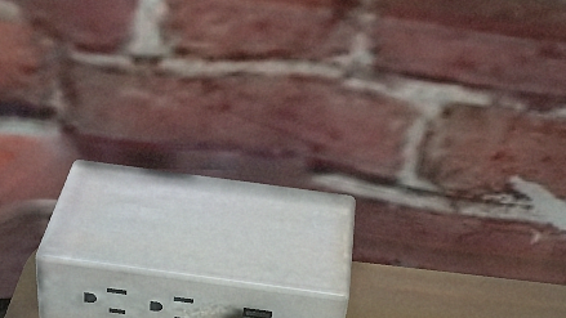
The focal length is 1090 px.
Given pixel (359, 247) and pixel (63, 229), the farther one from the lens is pixel (359, 247).
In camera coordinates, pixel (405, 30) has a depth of 50 centimeters.
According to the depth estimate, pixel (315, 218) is 52 centimeters from the camera.
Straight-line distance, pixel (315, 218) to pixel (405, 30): 10 centimeters.
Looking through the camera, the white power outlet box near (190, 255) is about 49 centimeters away.
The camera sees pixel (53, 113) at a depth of 54 centimeters.
